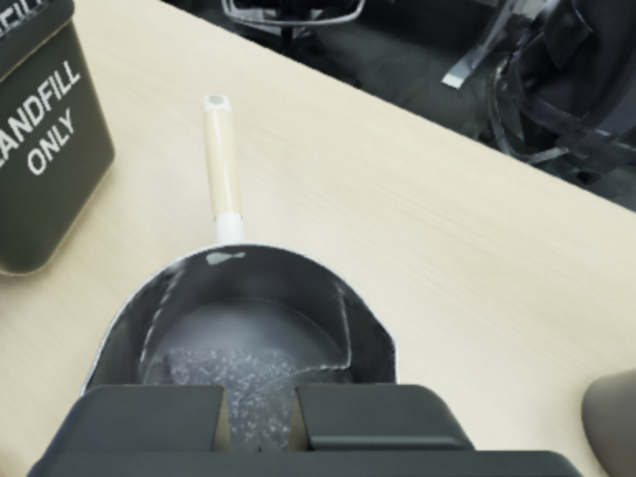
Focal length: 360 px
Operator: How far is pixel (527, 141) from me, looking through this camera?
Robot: Depth: 124.7 cm.
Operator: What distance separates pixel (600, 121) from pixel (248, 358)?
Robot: Just about 104.8 cm.
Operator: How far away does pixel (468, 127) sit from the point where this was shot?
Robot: 176.3 cm.
